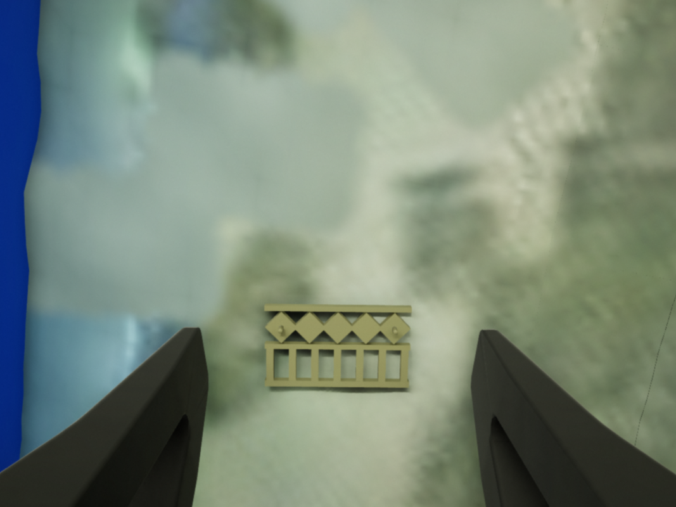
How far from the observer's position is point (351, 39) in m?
0.112

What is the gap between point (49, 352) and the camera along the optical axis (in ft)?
0.399

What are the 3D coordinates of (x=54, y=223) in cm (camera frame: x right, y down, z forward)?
(-5.3, -0.6, 11.7)

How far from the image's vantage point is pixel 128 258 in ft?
0.387

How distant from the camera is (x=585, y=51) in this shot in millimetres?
113

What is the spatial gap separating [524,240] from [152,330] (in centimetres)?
7.5

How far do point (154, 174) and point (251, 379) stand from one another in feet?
0.144

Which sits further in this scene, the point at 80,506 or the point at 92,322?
the point at 92,322

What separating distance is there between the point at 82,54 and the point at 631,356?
0.391 feet

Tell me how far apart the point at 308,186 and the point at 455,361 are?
0.147 ft

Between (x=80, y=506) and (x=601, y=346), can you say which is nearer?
(x=80, y=506)

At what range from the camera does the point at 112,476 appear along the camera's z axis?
0.227 feet

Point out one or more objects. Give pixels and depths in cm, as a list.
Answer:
- small khaki lattice plate [306, 327]: 11.9 cm

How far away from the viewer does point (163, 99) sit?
4.51 inches

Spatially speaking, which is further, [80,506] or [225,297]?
[225,297]

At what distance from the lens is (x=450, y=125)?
115 mm

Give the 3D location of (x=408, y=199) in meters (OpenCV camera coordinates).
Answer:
(0.013, -0.010, 0.117)

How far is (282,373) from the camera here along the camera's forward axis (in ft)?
0.406
